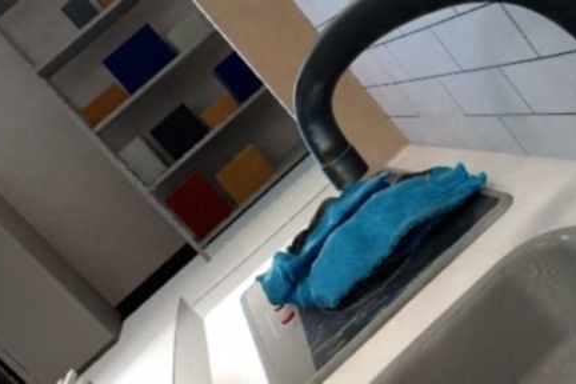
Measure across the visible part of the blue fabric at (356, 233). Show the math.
Physical size: about 16.8 cm
Opposite edges: (269, 303), (441, 166)
Size in the image = sqrt((441 - 269)^2 + (303 - 166)^2) = 220 px
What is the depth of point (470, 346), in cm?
35.7
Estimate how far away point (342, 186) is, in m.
0.33
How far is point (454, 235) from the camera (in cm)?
43.9
